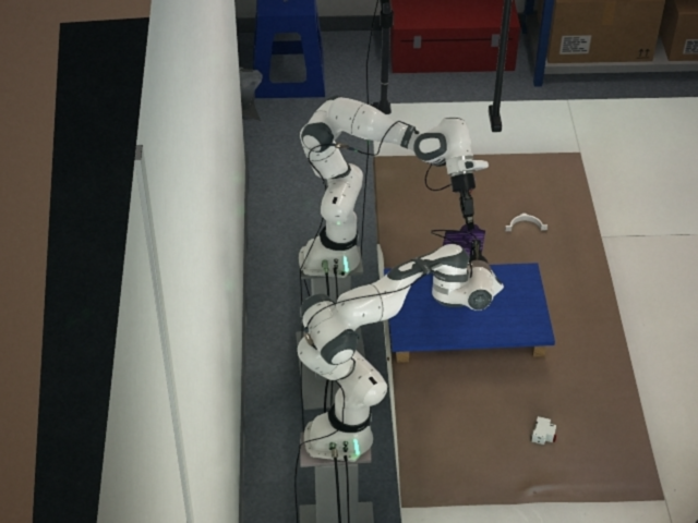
**Question:** Distance of the white circuit breaker located at column 544, row 428 from camera < 18 ft? Yes or no?
**Answer:** Yes.

**Question:** Does point column 321, row 351 fall at a range of less than 29 ft from the camera? Yes or no?
**Answer:** Yes.

**Question:** what's the real distance the white circuit breaker located at column 544, row 428 to point column 321, row 351
Tell me briefly.
**Answer:** Straight line: 2.8 ft.

**Question:** Is the camera closer to point column 333, row 389 than to point column 395, row 134? Yes or no?
**Answer:** No.

**Question:** How far away from the viewer does point column 286, row 392 sit? Tell me briefly.
**Answer:** Depth: 17.4 ft.

